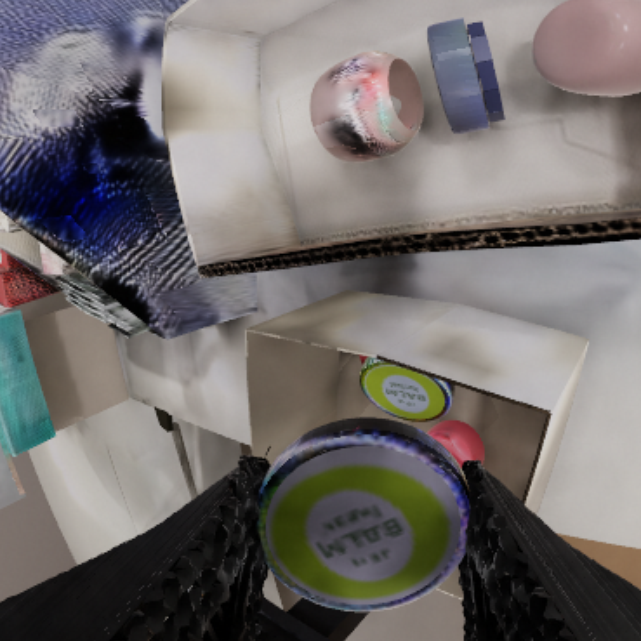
**you're the gripper. is the red box near x=28, y=284 less than 0.46 m from your fingertips?**
yes

